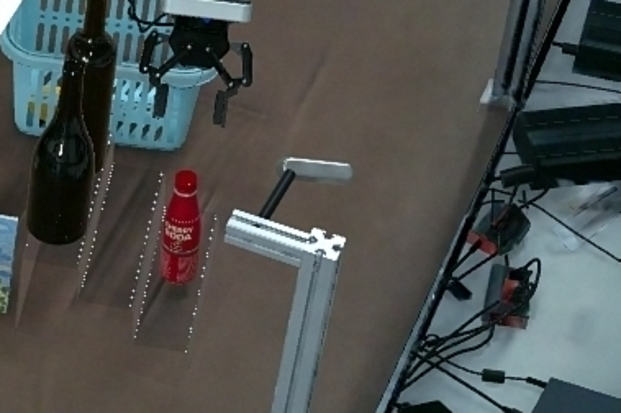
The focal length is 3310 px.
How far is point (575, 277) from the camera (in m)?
4.793
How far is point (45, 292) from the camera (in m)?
4.668
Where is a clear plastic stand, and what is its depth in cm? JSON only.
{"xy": [126, 204], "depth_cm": 468.6}
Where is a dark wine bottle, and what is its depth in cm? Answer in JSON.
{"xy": [64, 174], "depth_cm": 443.6}
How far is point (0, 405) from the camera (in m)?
4.500
